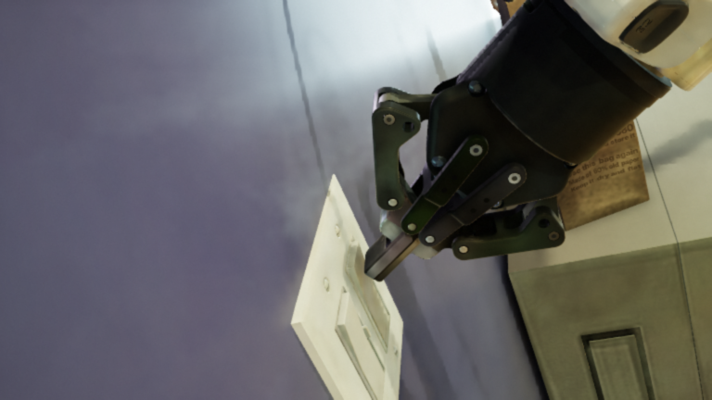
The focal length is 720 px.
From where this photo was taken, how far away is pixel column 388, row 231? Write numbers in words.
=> Three hundred eighty-eight millimetres
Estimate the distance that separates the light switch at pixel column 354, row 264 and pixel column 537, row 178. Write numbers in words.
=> One hundred ten millimetres
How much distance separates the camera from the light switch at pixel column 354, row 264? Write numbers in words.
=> Three hundred ninety-nine millimetres
